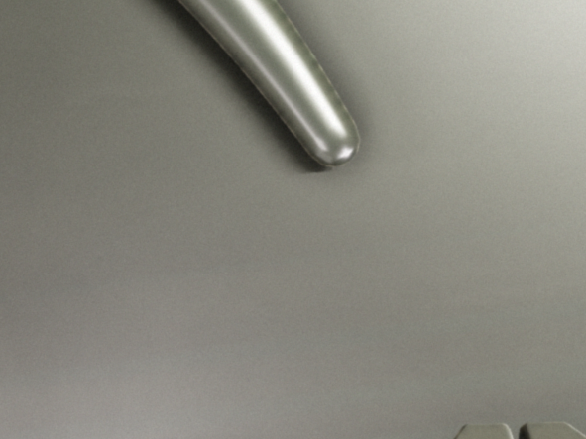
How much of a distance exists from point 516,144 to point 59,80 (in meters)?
0.067

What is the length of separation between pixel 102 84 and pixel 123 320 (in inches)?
1.40

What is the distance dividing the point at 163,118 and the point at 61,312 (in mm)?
34

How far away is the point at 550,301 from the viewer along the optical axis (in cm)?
18.1

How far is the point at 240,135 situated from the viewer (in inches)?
7.07

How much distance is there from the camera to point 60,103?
7.11 inches

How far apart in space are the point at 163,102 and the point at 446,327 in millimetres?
54

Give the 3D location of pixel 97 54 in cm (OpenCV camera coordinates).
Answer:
(-2.8, -2.4, 17.9)

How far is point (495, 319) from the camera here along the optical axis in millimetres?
182

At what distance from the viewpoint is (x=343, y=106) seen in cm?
17.3

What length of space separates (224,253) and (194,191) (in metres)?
0.010

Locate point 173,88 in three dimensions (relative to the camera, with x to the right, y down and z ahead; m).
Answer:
(-0.017, -0.019, 0.179)

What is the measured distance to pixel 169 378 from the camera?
7.37 inches

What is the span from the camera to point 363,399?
0.609 feet

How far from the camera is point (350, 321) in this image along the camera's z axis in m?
0.184

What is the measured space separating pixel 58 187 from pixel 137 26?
0.087 ft

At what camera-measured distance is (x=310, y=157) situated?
0.589ft

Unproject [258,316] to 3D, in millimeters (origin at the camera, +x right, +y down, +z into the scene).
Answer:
(-5, 15, 185)
